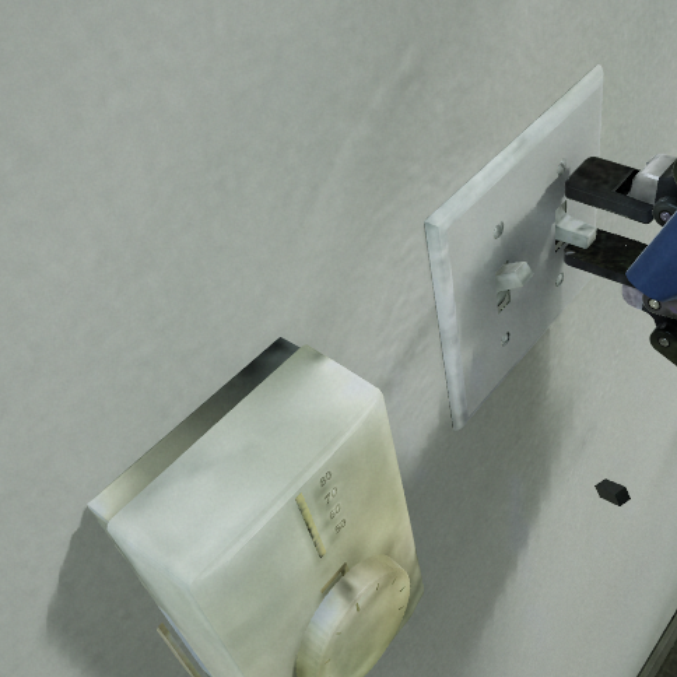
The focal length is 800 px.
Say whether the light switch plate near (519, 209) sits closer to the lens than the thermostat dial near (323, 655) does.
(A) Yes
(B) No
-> (B)
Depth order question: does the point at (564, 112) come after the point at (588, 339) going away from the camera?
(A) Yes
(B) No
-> (B)
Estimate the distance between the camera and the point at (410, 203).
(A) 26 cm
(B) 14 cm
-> (A)
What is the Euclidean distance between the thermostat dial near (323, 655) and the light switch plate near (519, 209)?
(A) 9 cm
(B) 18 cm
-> (B)
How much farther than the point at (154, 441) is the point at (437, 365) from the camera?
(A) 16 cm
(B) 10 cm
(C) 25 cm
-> (B)
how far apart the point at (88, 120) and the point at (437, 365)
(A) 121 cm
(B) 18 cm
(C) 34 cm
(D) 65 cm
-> (B)
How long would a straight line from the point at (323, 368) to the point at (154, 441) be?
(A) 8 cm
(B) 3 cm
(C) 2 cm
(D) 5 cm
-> (D)
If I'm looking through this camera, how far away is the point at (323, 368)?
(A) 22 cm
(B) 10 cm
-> (A)
